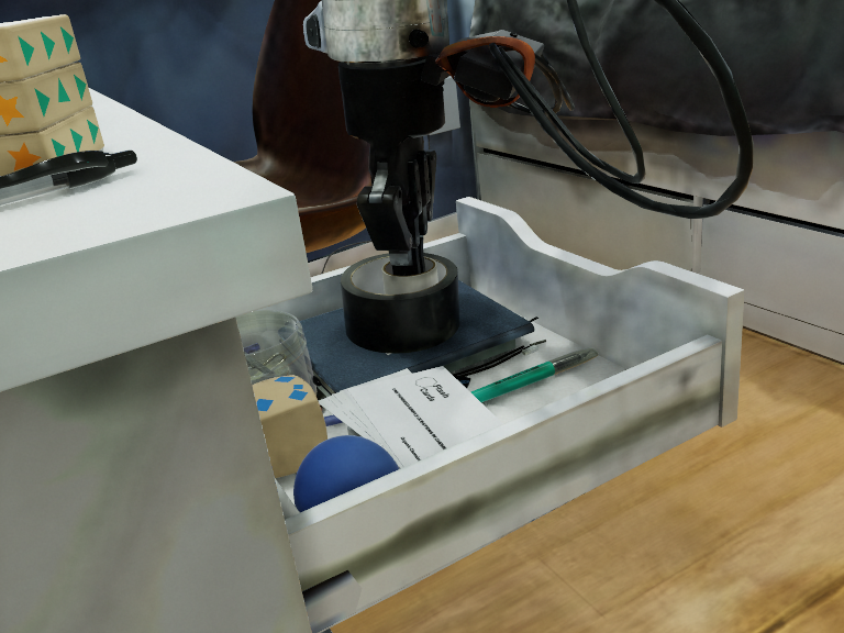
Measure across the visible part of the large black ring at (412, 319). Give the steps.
Actual size ≈ 9.4 cm
Opposite edges: (343, 305), (459, 300)
Size in the image = √((459 − 343)² + (305 − 300)²) = 116 px
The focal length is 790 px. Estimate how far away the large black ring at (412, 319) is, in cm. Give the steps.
Depth = focal length × actual size ÷ size in the image = 790 × 9.4 ÷ 116 = 64.0 cm
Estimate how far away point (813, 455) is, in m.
1.254
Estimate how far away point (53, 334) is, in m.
0.223
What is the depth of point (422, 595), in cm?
108.4
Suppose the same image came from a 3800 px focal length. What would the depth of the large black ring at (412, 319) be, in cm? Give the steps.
Depth = focal length × actual size ÷ size in the image = 3800 × 9.4 ÷ 116 = 307.9 cm
